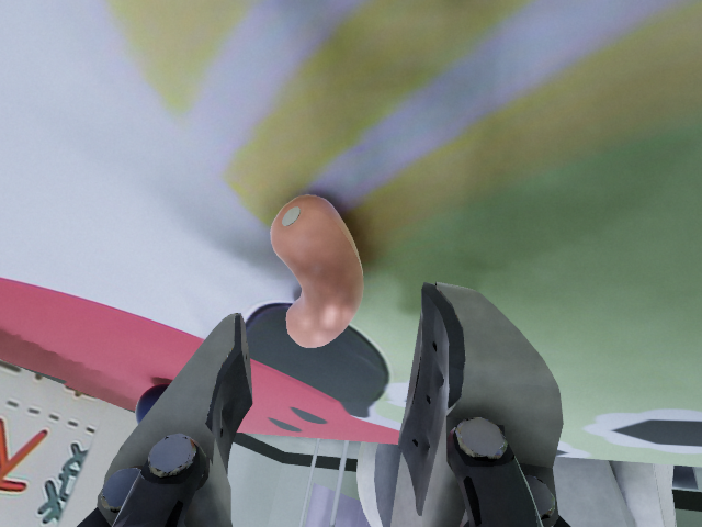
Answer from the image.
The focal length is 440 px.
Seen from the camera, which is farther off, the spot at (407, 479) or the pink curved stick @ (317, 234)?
The spot at (407, 479)
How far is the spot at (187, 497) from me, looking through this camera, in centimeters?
7.1 centimeters
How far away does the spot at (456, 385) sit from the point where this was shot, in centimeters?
7.9 centimeters
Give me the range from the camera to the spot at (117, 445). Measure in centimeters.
46.8 centimeters
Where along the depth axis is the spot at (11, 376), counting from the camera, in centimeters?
39.2 centimeters
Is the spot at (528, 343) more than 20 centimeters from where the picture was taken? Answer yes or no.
No
